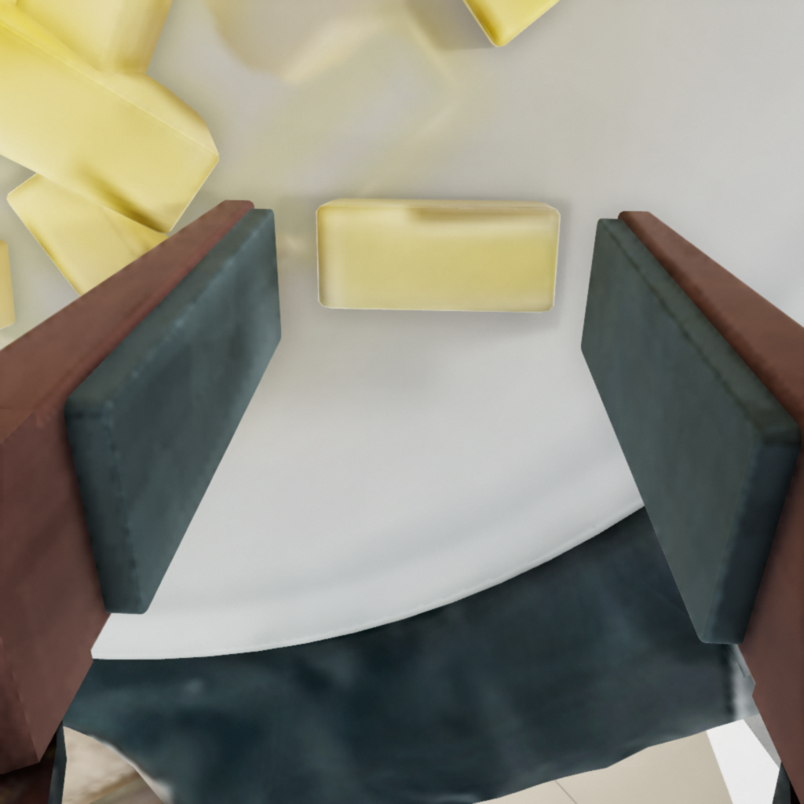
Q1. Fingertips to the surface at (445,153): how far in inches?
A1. 0.8 inches.

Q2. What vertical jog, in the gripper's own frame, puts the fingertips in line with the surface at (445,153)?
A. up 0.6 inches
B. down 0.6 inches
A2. A. up 0.6 inches

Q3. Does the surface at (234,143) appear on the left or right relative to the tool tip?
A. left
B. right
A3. A. left

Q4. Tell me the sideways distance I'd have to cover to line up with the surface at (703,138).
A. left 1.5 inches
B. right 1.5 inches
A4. B. right 1.5 inches

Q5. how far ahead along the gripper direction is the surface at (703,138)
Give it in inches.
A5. 0.5 inches.

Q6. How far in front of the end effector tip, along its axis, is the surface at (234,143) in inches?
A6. 0.5 inches.

